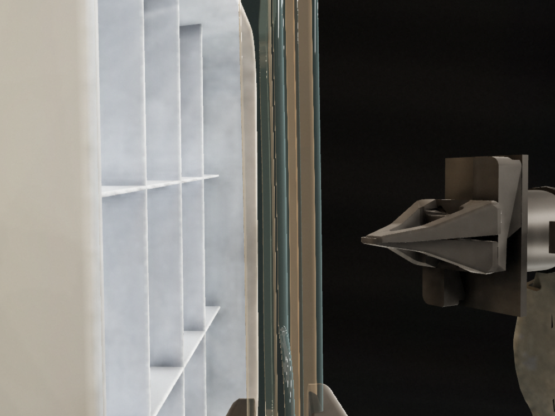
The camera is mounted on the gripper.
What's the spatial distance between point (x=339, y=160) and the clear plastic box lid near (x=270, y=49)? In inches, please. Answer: Straight line: 48.2 inches.
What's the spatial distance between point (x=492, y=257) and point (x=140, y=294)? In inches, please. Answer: Straight line: 10.2 inches.
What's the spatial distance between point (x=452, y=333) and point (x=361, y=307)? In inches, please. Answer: Straight line: 7.6 inches.
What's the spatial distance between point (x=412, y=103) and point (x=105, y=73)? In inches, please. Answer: Straight line: 42.7 inches.
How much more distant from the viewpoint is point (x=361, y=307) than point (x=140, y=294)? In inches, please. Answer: Depth difference is 44.9 inches.
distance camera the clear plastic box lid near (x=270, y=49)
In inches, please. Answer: It's 3.7 inches away.
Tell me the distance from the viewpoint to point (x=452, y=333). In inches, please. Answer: The depth is 54.2 inches.
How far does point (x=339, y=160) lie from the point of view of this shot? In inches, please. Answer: I'd estimate 51.5 inches.
